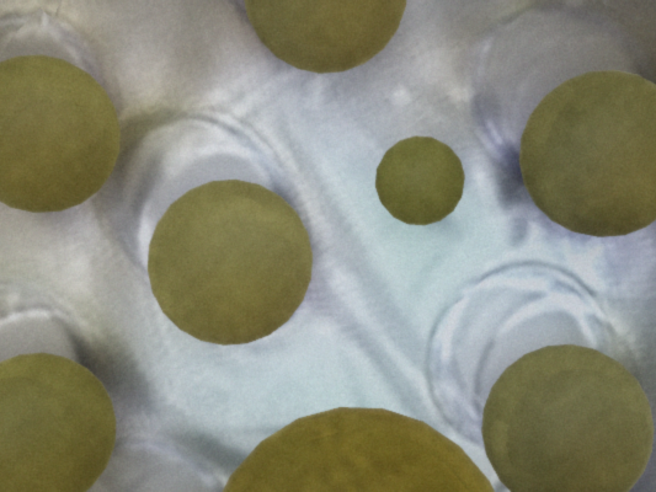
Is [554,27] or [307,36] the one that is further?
[554,27]

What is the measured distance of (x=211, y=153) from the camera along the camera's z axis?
20.3cm

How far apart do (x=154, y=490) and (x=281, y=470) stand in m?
0.12

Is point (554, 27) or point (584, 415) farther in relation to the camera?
point (554, 27)

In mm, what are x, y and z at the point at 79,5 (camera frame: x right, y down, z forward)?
(-56, -55, 195)

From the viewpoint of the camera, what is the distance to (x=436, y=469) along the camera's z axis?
0.10 meters

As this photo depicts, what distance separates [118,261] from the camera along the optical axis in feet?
0.68

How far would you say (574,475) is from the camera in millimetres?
170

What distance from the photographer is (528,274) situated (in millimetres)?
201

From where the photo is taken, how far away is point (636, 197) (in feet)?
0.55

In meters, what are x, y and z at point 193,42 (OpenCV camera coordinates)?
(-0.032, -0.048, 0.201)

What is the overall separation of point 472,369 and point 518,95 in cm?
6.6

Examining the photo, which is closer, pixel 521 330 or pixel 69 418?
pixel 69 418

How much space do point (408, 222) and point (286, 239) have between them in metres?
0.03

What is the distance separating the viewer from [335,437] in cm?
10.4

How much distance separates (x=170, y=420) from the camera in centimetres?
20.7

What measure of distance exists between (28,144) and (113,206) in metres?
0.04

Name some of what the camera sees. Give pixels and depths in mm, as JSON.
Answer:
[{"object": "filling ball", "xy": [435, 182], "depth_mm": 179}, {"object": "olive-green ball", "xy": [257, 252], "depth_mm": 175}]
